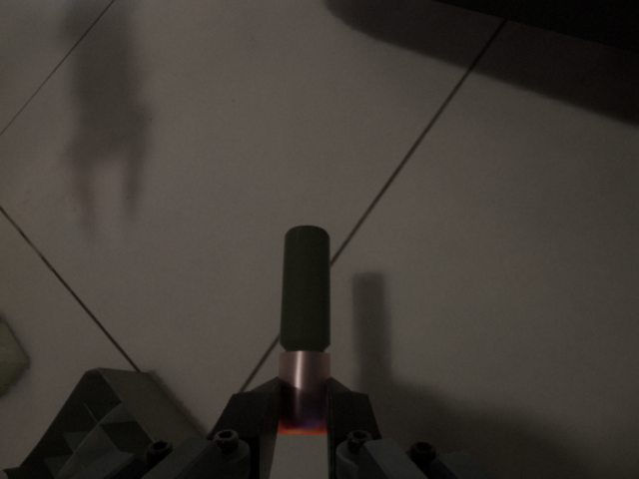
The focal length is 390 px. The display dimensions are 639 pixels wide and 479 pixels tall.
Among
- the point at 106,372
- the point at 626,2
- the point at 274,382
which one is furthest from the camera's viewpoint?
the point at 106,372

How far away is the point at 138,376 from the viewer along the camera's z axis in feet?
0.822

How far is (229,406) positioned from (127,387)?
0.155 m

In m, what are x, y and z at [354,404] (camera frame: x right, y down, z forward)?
(0.010, 0.046, 0.110)

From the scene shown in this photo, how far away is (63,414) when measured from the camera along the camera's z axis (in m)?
0.229

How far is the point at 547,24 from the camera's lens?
7.44 inches

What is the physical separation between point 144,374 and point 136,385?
20mm

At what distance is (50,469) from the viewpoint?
8.98 inches

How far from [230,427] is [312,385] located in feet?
0.149

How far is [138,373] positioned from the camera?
0.254m

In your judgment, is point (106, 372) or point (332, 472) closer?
point (332, 472)

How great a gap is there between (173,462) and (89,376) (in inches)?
8.06

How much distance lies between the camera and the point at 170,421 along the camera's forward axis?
22.8 cm

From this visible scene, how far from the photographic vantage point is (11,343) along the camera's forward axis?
0.309 m

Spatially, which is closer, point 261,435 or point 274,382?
point 261,435

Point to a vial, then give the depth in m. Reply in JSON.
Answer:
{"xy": [306, 373], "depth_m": 0.138}

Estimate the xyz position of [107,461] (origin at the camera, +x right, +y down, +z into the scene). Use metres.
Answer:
(-0.036, 0.038, 0.067)

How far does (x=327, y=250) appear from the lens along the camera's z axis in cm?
16.3
